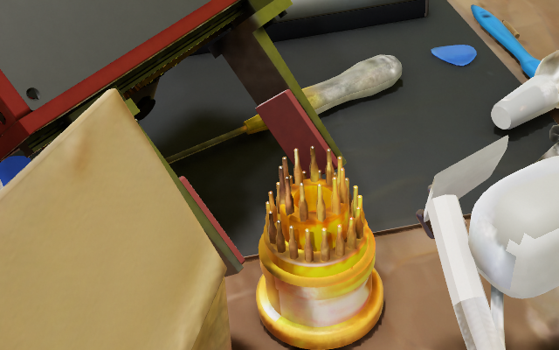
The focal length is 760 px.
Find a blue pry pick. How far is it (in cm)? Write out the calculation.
Location: (459, 53)
Edges: (434, 55), (476, 55)
Span in the image = 476 - 434 = 42 px
Real span: about 2.7 cm
Depth = focal length * real span / span in the image = 760 * 2.7 / 42 = 48.9 cm
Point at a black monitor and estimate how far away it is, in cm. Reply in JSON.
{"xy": [318, 24], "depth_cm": 53.4}
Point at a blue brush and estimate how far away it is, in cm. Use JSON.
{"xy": [521, 53], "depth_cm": 49.3}
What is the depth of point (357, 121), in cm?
45.1
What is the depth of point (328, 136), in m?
0.338
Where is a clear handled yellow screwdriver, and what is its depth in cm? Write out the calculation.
Location: (355, 87)
Edges: (347, 69), (360, 97)
Span in the image = sqrt((360 - 347)^2 + (97 - 69)^2) = 31 px
Real span: about 1.9 cm
Depth = focal length * real span / span in the image = 760 * 1.9 / 31 = 46.6 cm
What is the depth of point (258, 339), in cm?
32.8
